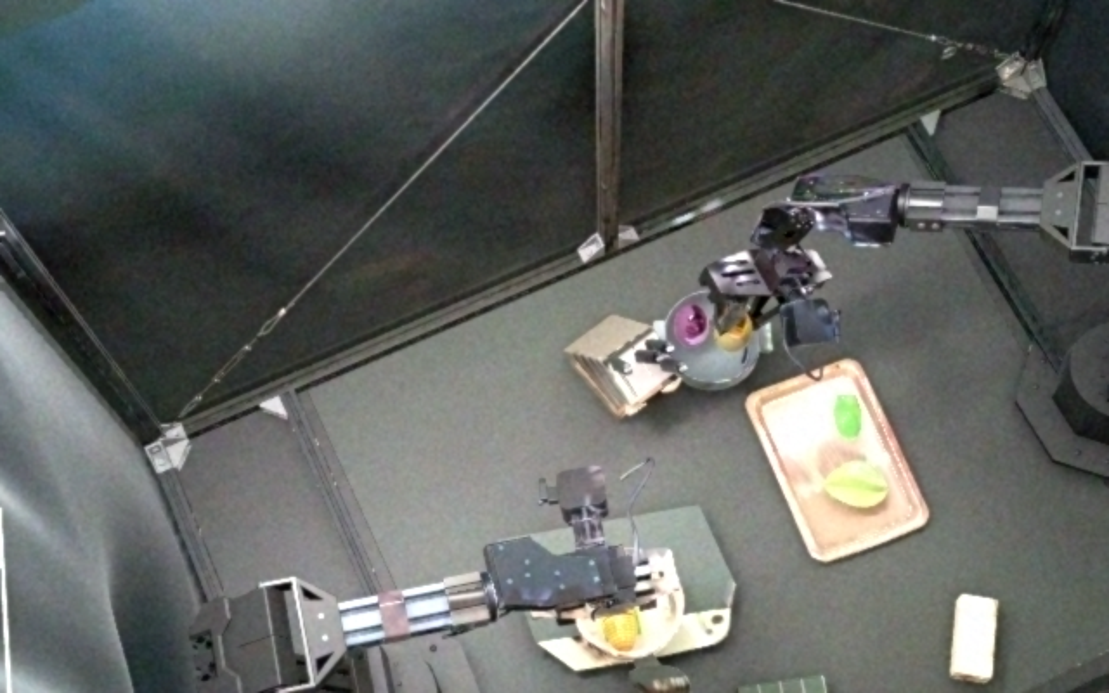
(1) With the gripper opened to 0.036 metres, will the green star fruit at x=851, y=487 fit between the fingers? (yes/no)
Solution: no
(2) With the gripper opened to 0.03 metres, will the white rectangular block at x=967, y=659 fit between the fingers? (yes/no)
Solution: no
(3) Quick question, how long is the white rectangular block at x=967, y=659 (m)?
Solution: 0.09 metres
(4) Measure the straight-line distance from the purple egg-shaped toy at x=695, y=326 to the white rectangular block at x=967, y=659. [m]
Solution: 0.49 metres
